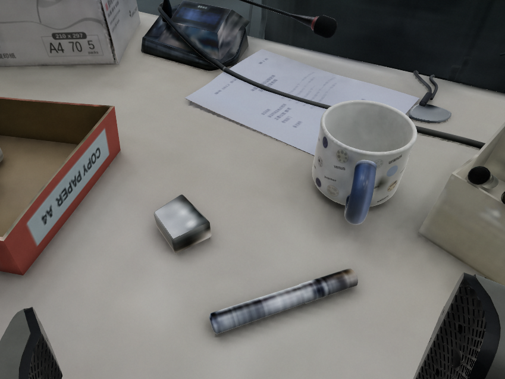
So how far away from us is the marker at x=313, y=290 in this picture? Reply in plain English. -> Looking through the camera, the marker at x=313, y=290 is about 33.2cm away.
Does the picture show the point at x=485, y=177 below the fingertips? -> No.
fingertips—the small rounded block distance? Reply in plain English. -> From the end effector fingertips to the small rounded block it is 25.6cm.
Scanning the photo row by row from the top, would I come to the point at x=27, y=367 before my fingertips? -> No.
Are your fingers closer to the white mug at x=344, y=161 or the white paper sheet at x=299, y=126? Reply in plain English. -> The fingertips lie closer to one of the white mug and the white paper sheet at x=299, y=126: the white mug.
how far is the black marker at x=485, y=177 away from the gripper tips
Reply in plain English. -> The Euclidean distance from the gripper fingertips to the black marker at x=485, y=177 is 30.2cm.
